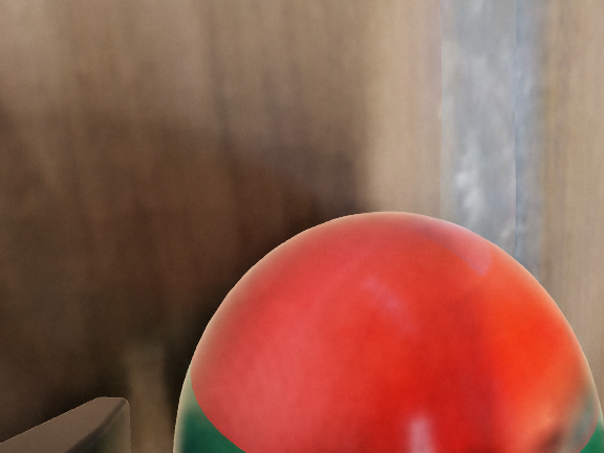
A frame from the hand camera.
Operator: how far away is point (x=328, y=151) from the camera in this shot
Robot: Approximately 12.1 cm.
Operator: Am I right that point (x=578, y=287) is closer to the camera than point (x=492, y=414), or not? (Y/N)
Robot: N.
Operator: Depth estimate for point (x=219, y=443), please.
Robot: Depth: 8.5 cm.
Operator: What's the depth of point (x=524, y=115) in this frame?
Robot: Depth: 14.0 cm.
